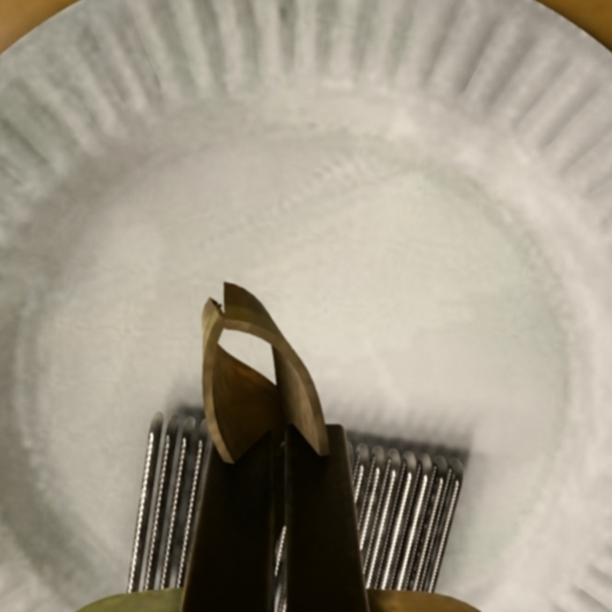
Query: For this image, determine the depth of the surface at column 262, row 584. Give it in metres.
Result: about 0.067 metres
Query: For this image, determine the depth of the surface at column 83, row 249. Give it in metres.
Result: about 0.195 metres
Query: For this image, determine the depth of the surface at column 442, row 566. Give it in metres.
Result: about 0.222 metres
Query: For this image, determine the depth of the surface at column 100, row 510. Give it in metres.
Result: about 0.216 metres
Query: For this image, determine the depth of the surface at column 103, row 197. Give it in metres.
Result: about 0.190 metres
